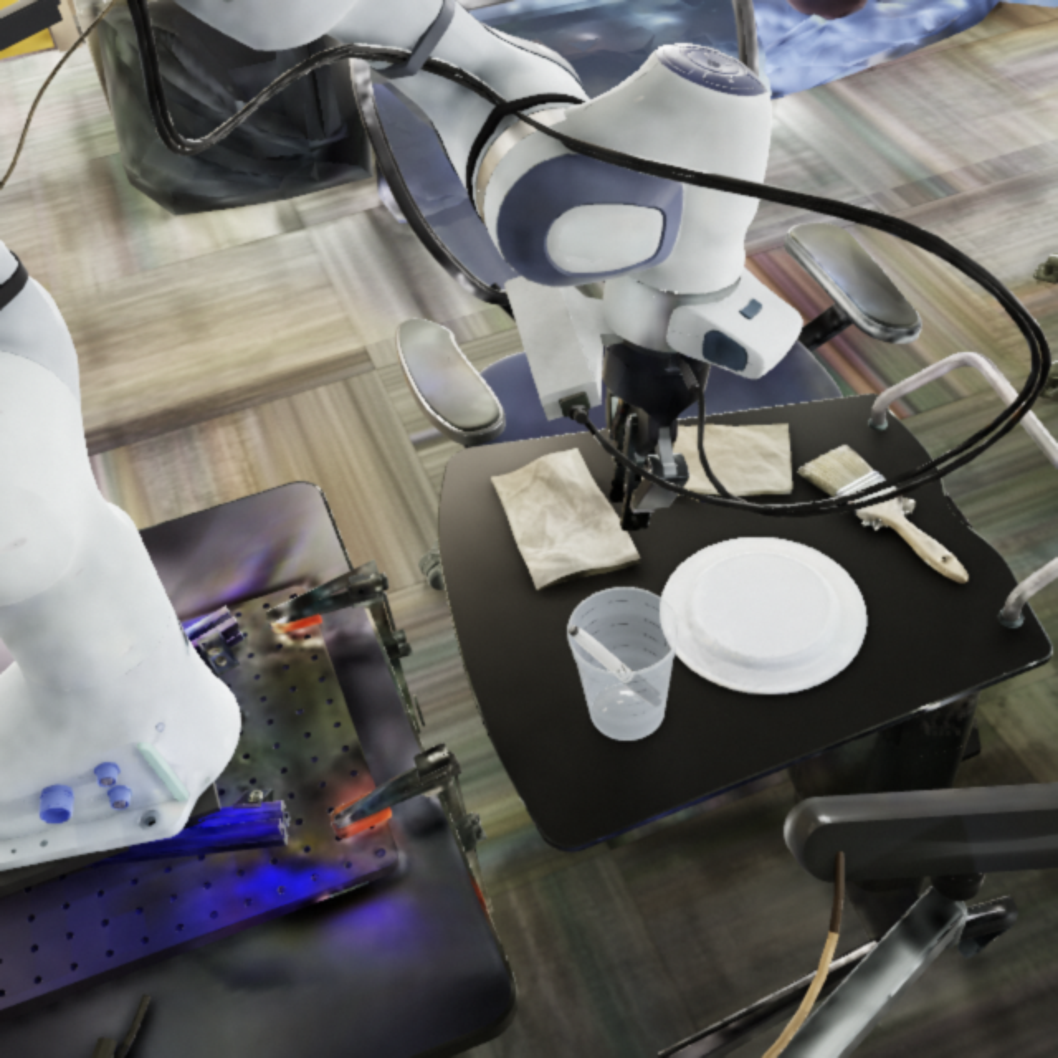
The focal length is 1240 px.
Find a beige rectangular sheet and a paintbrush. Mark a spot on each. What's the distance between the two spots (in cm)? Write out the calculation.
Beige rectangular sheet: pixel (556, 541), depth ≈ 124.2 cm
Paintbrush: pixel (944, 559), depth ≈ 118.7 cm
Difference across the image ≈ 37.0 cm
Depth difference = 124.2 - 118.7 = 5.5 cm
Distance = √(difference across the image² + depth difference²) = √(37.0² + 5.5²) = 37.4 cm
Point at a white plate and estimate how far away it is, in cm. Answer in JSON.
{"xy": [802, 607], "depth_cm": 115.5}
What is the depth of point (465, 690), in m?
2.00
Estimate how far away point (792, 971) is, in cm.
164.1
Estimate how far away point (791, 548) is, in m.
1.22
